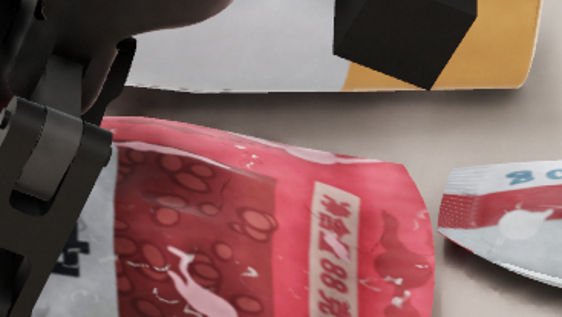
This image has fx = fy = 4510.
dist the spot at pixel (447, 184) to the spot at pixel (49, 282), in metres? Answer: 0.131
What distance is there between the spot at pixel (141, 216) and the spot at pixel (198, 0), in metres? Answer: 0.104
What's the z-distance of the spot at pixel (39, 101) from the camera, in metres? Answer: 1.050
Is the spot at pixel (391, 78) less than 2 m away from where the picture was taken? Yes or no? Answer: Yes
What is the distance between the spot at pixel (39, 101) and the spot at pixel (17, 49), measured point to point, in metres? Answer: 0.018
depth from camera for the spot at pixel (49, 282)
Give it in metres. Answer: 1.123
Compute the depth of the spot at pixel (447, 184) in camera coordinates. Give it in metres. Answer: 1.202
